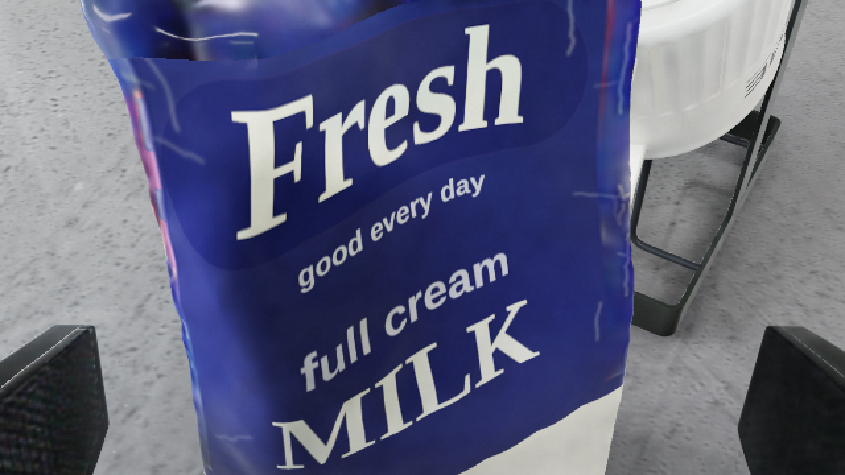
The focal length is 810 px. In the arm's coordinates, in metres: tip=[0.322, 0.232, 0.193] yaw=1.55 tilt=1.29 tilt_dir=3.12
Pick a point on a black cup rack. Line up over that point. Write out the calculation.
Black cup rack: pixel (759, 126)
Spot straight below the gripper: below the picture
Error right in the picture: about 0.112 m
Error up in the picture: about 0.148 m
Picture right, in the arm's axes = (cos(yaw), sin(yaw)) = (cos(1.55), sin(1.55)) = (0.021, 1.000)
Picture up, in the arm's axes = (-sin(yaw), cos(yaw)) = (-1.000, 0.021)
Move = error right * picture right + error up * picture up = 0.112 * (0.021, 1.000) + 0.148 * (-1.000, 0.021) = (-0.146, 0.115) m
Goal = tip + move = (0.322, 0.232) + (-0.146, 0.115) = (0.176, 0.347) m
Length of the move = sqrt((-0.146)^2 + 0.115^2) = 0.186 m
Lined up already (within 0.02 m)? 0.186 >= 0.02, so no
